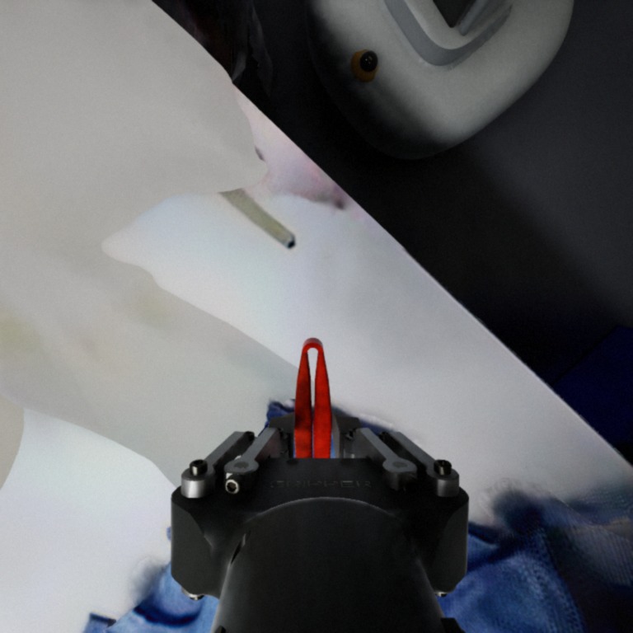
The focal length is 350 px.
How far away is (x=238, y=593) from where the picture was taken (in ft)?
0.215

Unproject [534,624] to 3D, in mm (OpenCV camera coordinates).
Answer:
(176, 248, 285)

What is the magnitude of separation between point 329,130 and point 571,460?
102.5 cm

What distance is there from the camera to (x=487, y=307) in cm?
120.7

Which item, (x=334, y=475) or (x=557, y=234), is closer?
(x=334, y=475)

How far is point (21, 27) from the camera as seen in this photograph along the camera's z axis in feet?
0.727

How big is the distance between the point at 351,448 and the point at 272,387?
156 mm

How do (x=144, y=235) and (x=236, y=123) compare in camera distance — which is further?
(x=144, y=235)

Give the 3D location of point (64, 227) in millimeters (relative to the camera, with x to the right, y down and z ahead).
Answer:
(-189, -66, 264)

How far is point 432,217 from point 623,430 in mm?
815

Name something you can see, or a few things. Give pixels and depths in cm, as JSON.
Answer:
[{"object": "red thread scissors", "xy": [323, 438], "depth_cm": 21.8}]

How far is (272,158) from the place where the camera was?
0.885 ft

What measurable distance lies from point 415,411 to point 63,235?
0.324 metres

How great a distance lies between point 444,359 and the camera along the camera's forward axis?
0.313m

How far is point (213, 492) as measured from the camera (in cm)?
11.0

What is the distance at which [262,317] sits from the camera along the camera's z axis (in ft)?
0.979

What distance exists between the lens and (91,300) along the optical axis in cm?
27.5

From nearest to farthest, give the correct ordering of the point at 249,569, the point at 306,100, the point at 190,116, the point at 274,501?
the point at 249,569 → the point at 274,501 → the point at 190,116 → the point at 306,100
